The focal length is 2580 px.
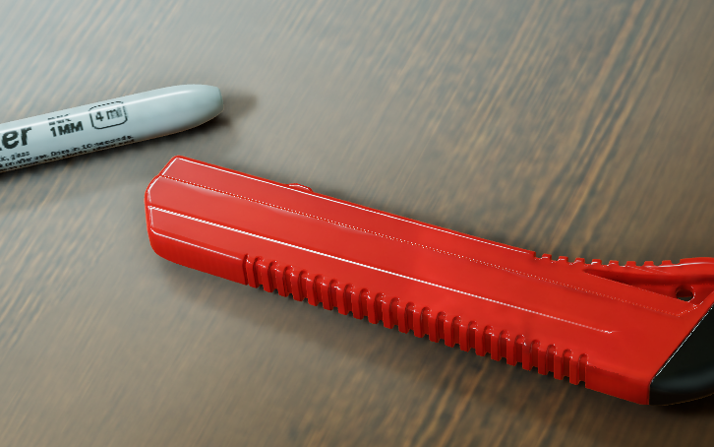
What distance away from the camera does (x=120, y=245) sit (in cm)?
60.6

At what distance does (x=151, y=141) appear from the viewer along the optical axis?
24.51 inches

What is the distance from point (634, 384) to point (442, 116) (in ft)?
0.306

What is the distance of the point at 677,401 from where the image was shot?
56.9 cm

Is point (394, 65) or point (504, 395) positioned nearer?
point (504, 395)

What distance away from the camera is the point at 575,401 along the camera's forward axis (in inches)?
22.83

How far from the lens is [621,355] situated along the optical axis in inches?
22.36

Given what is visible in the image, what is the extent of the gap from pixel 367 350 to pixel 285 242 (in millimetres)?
31

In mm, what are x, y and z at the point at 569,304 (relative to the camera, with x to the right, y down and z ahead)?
(48, 18, 576)

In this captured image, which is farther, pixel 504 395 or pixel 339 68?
pixel 339 68

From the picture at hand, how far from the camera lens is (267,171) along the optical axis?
0.617 m

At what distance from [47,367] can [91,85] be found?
0.262 feet

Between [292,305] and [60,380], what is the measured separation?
0.056m

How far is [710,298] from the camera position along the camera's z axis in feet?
1.886

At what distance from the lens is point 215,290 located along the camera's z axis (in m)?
0.599

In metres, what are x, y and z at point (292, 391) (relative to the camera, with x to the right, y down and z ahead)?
(-0.015, 0.038, 0.583)

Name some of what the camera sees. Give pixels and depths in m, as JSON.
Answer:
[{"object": "red box cutter", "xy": [257, 241], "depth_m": 0.591}]

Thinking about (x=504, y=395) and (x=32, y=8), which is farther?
(x=32, y=8)
